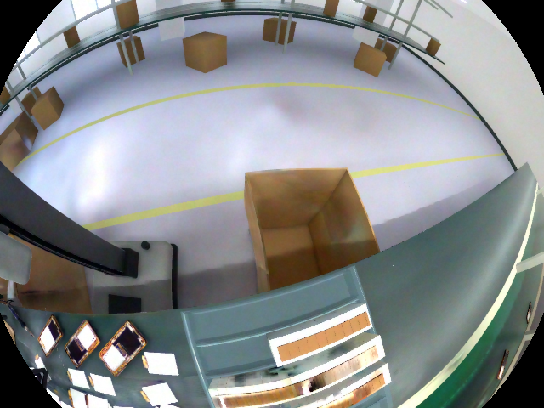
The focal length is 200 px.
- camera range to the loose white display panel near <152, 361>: 22.6 centimetres
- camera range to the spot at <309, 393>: 19.2 centimetres
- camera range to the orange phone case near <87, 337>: 20.9 centimetres
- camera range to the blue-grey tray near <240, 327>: 28.1 centimetres
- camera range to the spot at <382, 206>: 132.2 centimetres
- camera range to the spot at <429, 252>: 37.9 centimetres
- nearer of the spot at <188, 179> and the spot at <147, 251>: the spot at <147, 251>
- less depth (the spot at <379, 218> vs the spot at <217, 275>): the spot at <217, 275>
